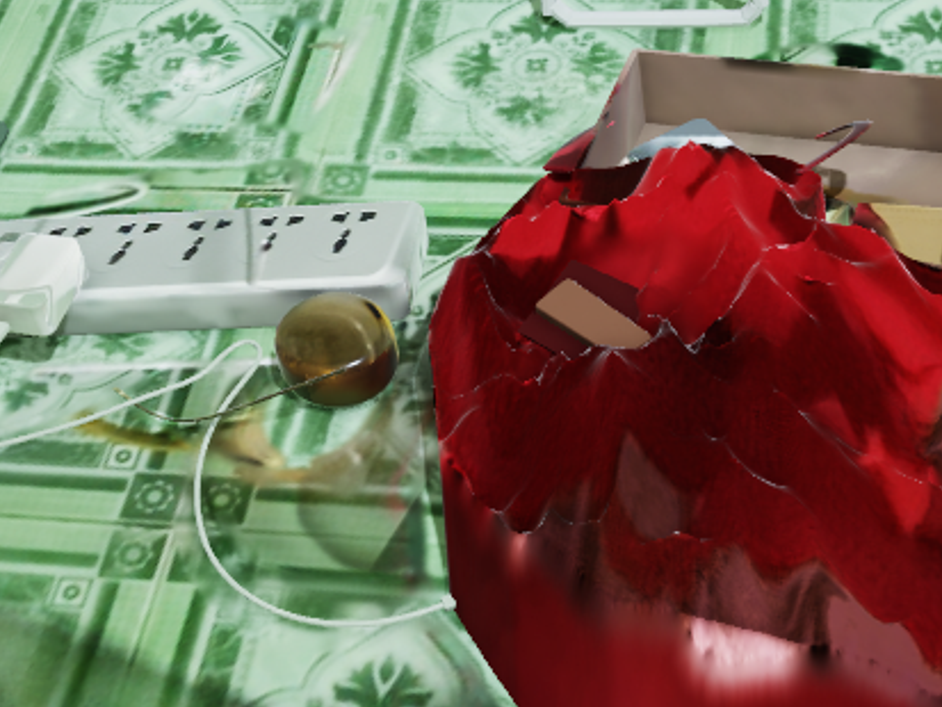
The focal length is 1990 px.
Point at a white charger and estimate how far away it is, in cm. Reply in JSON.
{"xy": [49, 272], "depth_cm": 143.1}
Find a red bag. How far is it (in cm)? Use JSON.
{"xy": [767, 491], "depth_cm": 117.0}
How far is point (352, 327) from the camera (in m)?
1.385
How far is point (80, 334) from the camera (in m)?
1.484
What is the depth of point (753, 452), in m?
1.200
